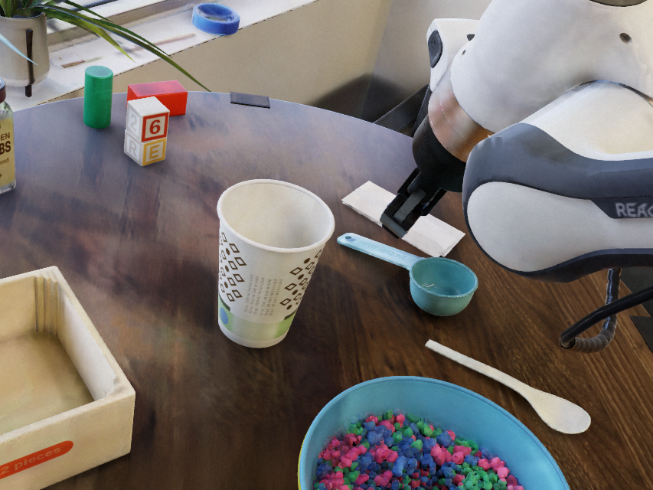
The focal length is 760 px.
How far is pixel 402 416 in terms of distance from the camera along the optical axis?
0.53m

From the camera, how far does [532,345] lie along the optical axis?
68.9 cm

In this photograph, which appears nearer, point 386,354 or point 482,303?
point 386,354

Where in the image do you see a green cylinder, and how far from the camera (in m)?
[94,76], 0.777 m

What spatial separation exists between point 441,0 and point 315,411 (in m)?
1.71

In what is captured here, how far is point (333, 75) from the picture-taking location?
2.06 m

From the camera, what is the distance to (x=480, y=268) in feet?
2.51

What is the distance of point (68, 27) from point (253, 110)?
596 mm

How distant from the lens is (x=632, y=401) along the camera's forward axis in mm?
659

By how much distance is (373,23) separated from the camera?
2110 millimetres

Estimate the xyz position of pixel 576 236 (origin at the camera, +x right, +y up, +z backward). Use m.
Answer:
(0.138, 0.004, -0.419)

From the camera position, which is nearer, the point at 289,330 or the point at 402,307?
the point at 289,330

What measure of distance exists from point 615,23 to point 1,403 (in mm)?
460

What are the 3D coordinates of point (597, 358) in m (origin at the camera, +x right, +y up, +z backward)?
(0.247, -0.104, -0.694)

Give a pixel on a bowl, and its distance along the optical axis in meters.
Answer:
(459, 402), 0.531 meters

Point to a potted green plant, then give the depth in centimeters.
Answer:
(1, 27), 111.3 centimeters

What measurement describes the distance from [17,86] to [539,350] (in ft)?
2.93

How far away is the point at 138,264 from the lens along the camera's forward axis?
2.171ft

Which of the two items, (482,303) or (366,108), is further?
(366,108)

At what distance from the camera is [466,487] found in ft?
1.64

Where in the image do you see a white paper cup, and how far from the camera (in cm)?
(289, 220), 61.6 cm
